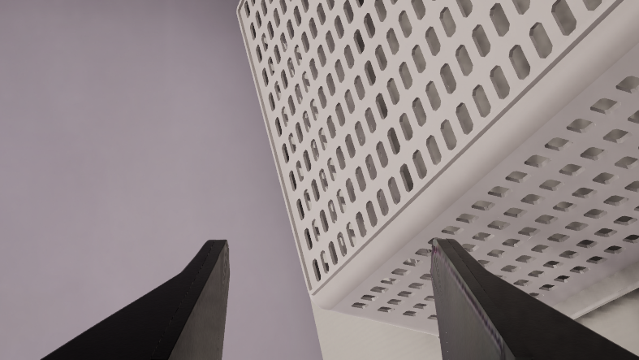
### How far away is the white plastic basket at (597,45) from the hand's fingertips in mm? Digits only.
98

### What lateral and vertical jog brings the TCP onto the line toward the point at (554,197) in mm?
right by 82, up by 13

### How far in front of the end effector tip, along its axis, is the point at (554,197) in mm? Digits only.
59

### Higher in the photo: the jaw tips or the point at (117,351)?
The jaw tips.

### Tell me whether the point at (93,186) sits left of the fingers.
Yes.

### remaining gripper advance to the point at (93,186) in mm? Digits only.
360

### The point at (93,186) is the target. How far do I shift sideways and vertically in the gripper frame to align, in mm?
left by 182, down by 51

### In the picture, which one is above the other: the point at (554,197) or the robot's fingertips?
The point at (554,197).

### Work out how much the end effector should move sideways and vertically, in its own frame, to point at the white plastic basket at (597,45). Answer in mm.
right by 71, up by 68

